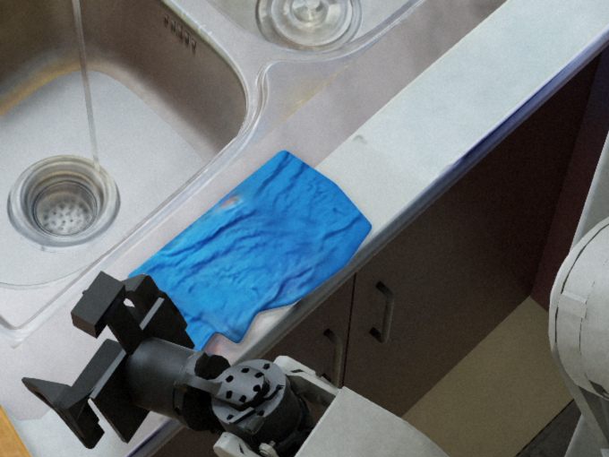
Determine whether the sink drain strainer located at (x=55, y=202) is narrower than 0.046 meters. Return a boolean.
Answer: false
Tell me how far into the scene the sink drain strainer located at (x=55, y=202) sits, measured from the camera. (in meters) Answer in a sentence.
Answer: It's about 2.05 meters away.
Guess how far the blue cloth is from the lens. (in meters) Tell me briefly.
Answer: Roughly 1.77 meters from the viewpoint.
